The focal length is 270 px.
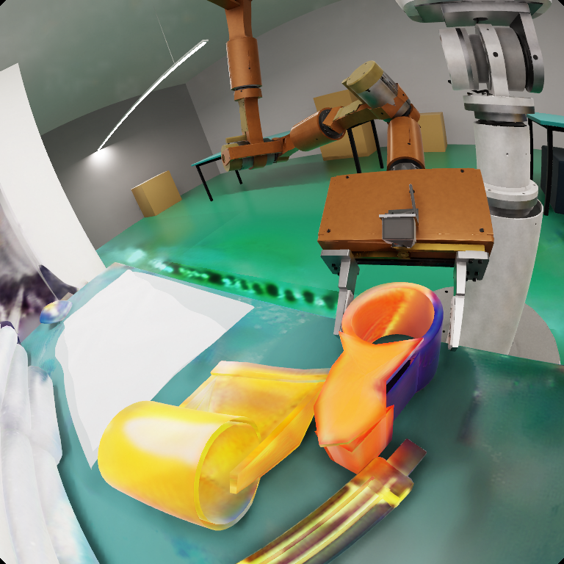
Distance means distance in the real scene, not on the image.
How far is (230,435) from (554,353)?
0.825 metres

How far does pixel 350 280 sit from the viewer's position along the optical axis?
0.231m

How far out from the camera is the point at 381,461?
138 mm

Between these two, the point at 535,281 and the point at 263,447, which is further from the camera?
the point at 535,281

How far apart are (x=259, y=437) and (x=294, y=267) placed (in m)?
1.709

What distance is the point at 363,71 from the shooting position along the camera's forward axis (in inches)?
9.50

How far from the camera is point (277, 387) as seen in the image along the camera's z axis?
175mm

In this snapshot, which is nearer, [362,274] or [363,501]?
[363,501]

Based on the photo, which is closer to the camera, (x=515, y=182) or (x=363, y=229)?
(x=363, y=229)

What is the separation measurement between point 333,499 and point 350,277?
0.569 ft

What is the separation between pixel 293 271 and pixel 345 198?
1.583 metres

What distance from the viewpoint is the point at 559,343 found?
0.713m

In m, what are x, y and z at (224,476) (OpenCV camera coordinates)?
(-0.044, 0.147, 0.167)

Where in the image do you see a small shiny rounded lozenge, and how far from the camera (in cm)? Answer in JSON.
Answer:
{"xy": [51, 311], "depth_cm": 53.5}

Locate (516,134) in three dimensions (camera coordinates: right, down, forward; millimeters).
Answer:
(344, -216, 250)

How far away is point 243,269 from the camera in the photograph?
6.792 ft

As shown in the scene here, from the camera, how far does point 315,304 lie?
148.5 centimetres

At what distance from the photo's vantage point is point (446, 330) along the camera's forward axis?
0.666 m
